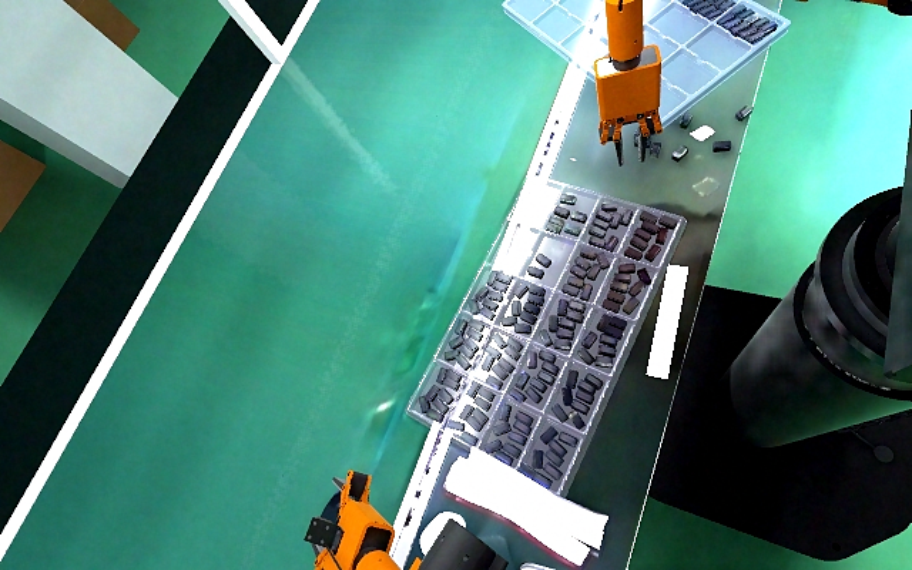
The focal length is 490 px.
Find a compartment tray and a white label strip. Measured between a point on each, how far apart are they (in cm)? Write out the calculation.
Compartment tray: at (485, 384), depth ≈ 80.7 cm
White label strip: at (673, 295), depth ≈ 77.4 cm
Gap across the image ≈ 33.2 cm
Depth gap = 80.7 − 77.4 = 3.3 cm
Straight-line distance = √(gap across the image² + depth gap²) = √(33.2² + 3.3²) = 33.4 cm
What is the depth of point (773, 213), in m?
1.470
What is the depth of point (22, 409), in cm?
117.4
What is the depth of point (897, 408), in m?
0.456
